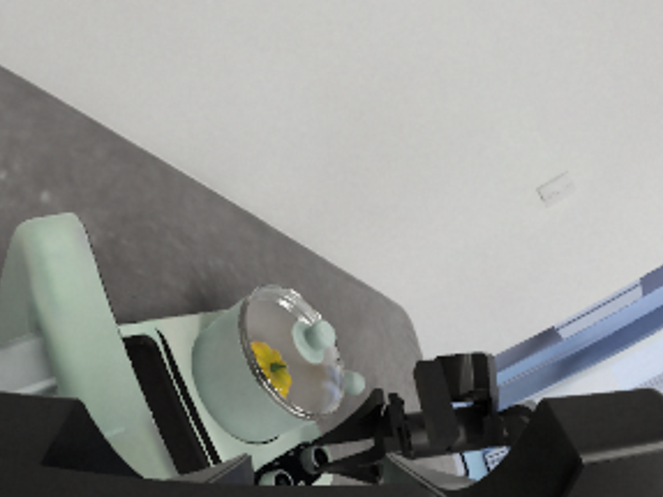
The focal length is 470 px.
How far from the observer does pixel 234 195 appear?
0.833 meters

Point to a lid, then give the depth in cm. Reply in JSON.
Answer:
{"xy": [271, 310], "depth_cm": 47.7}

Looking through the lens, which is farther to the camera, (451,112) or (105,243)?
(451,112)

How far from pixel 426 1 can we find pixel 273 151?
0.346 metres

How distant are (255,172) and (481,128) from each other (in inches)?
16.33

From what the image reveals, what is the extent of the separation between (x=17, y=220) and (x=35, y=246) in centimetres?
33.1

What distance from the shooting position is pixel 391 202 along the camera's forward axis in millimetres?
929

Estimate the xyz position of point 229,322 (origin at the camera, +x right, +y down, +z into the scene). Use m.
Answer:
(-0.104, 0.074, 0.466)

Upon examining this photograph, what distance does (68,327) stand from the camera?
183mm

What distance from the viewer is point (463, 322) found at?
1.414 meters

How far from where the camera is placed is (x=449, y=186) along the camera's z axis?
921 mm

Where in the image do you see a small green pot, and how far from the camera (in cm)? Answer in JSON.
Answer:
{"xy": [236, 414], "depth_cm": 45.0}

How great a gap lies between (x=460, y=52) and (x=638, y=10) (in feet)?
1.165

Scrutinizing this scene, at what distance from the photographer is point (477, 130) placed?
32.13 inches

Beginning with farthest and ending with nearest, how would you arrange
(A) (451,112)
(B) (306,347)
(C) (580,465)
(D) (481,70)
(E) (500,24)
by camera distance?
(A) (451,112) → (D) (481,70) → (E) (500,24) → (B) (306,347) → (C) (580,465)

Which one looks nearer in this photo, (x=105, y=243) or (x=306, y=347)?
(x=306, y=347)

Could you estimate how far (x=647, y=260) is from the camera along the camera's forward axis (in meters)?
1.355

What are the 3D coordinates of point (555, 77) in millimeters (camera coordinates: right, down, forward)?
(396, -315, 739)

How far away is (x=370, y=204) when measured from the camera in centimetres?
92.3
